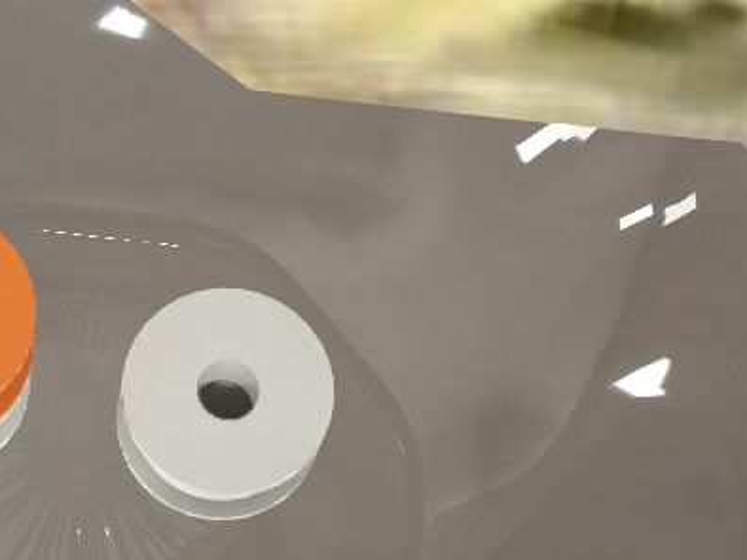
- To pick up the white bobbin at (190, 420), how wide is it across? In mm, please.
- around 21 mm
